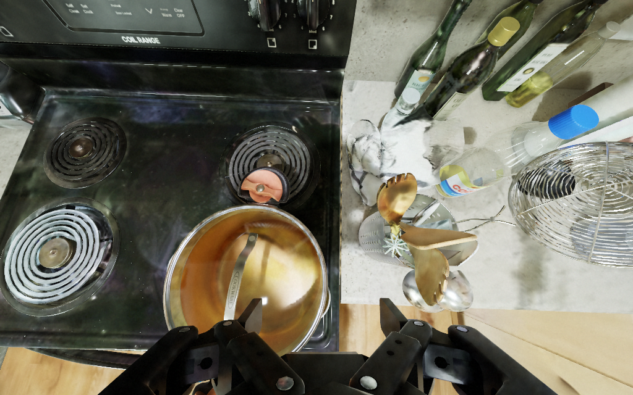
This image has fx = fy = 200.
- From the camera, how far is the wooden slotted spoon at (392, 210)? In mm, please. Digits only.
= 310
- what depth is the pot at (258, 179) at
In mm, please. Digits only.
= 315
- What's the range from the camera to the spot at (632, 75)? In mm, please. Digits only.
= 373
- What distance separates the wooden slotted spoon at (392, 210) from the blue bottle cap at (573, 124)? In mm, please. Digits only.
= 249
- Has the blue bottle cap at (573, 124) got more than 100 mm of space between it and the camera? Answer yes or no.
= yes
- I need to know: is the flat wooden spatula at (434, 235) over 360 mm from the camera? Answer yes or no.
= no
